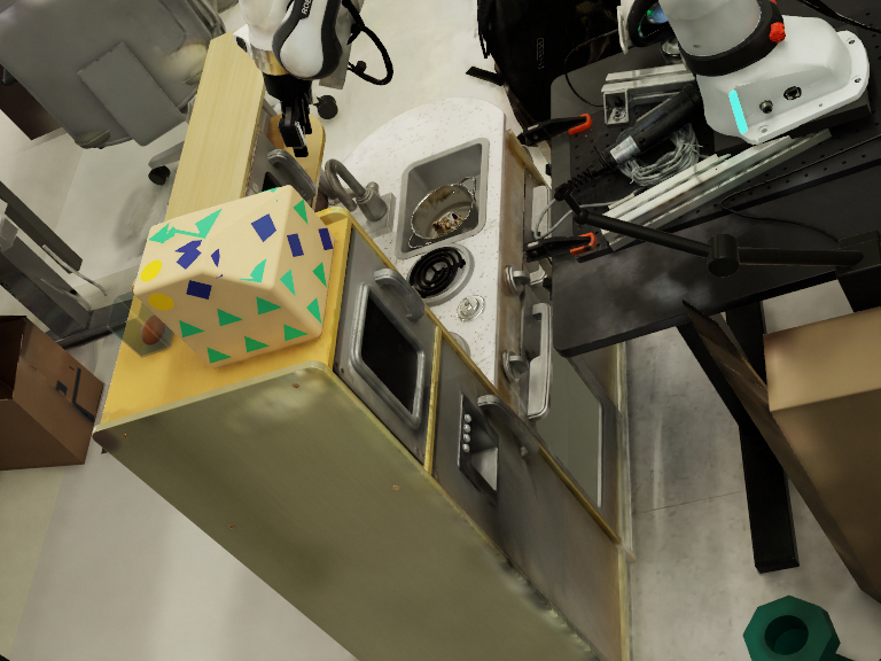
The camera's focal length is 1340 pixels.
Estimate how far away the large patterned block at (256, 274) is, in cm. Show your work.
Actual span ≈ 26.4 cm
Edges: (147, 307), (333, 252)
Span in the image = sqrt((333 - 147)^2 + (307 - 252)^2) = 194 px
Depth = focal length * actual span / span in the image = 1340 * 26.4 / 194 = 182.4 cm
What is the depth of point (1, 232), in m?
3.340
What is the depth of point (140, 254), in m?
4.066
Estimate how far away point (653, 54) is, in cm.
216.5
